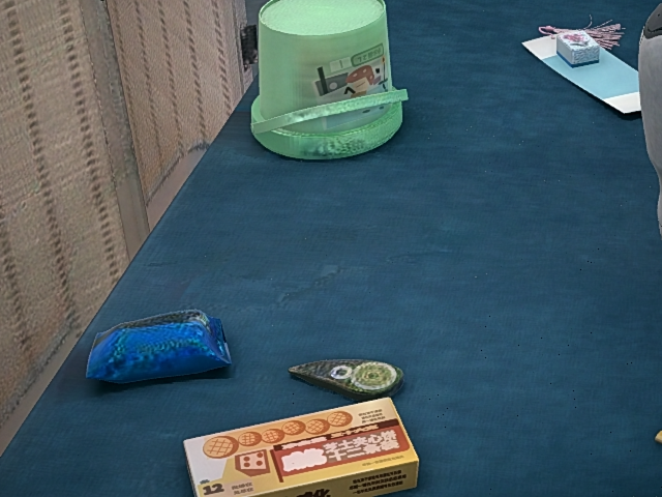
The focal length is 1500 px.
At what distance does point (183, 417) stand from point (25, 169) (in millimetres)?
571

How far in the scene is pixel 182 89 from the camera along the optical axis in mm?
2446

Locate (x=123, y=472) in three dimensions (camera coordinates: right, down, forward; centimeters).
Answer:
(-14.5, 15.7, 105.1)

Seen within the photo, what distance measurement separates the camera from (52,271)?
5.443 feet

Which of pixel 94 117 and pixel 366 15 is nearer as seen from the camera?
pixel 366 15

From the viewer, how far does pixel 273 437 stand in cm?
103.7

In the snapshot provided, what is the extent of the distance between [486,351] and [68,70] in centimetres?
65.4

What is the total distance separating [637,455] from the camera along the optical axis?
3.375 feet

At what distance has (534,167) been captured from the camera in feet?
4.57

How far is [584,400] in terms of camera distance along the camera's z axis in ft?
3.56

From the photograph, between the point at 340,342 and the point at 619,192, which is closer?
the point at 340,342

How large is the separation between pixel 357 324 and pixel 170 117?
1297 mm

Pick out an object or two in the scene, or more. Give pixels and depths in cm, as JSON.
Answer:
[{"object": "small floral block", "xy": [575, 53], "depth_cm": 155.6}, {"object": "green upturned bucket", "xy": [349, 80], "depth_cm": 140.2}, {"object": "tasseled blue card", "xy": [622, 91], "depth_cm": 150.1}, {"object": "blue snack packet", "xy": [171, 347], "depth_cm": 112.9}]

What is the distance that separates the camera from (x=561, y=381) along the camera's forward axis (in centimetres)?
110.6

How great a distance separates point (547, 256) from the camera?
125.7 centimetres

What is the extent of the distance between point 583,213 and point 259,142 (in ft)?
1.12

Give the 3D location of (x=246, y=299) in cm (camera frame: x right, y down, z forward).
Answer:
(-6.9, 4.2, 123.1)

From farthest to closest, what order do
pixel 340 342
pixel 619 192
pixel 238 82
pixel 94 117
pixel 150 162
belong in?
1. pixel 238 82
2. pixel 150 162
3. pixel 94 117
4. pixel 619 192
5. pixel 340 342
